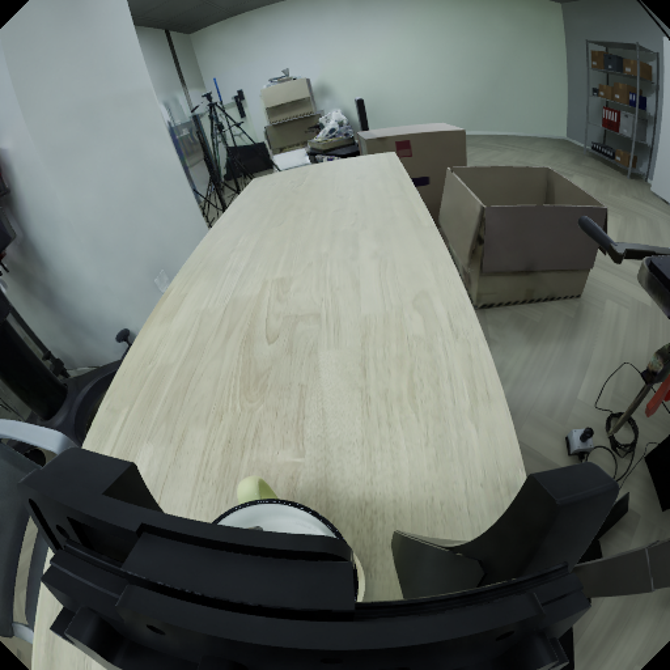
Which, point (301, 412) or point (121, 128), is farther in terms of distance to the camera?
point (121, 128)

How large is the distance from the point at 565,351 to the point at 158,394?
1.35 metres

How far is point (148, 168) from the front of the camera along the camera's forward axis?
4.311 feet

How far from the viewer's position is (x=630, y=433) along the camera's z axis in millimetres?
718

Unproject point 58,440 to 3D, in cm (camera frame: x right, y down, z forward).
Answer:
(-52.3, 19.9, 40.2)

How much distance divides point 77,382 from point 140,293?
53.4 cm

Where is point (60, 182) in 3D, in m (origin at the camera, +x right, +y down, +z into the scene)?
(-1.057, -0.588, 0.770)

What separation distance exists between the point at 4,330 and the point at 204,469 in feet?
4.08

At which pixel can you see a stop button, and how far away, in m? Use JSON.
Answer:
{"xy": [581, 444], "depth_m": 0.722}

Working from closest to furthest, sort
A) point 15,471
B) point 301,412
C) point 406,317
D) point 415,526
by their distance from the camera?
point 415,526 < point 301,412 < point 406,317 < point 15,471

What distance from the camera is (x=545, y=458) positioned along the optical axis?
2.569 feet

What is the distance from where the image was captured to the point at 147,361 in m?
0.40

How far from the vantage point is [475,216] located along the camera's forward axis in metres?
1.02

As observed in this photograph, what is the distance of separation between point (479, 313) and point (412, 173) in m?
0.92

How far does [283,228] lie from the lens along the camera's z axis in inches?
24.16

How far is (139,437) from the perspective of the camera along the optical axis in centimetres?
30.7

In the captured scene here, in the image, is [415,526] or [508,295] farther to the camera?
[508,295]

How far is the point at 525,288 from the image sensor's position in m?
1.20
